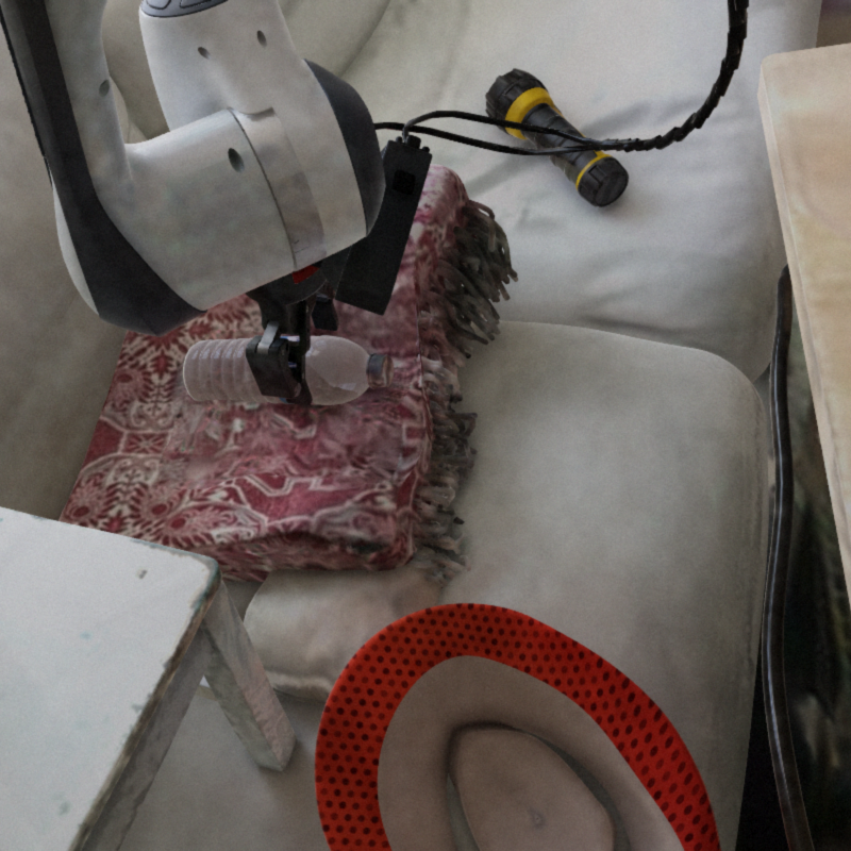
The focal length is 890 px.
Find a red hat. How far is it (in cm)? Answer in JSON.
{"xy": [443, 719], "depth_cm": 64.9}
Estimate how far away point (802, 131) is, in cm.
48.4
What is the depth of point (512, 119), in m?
1.018
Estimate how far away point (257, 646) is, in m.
0.723
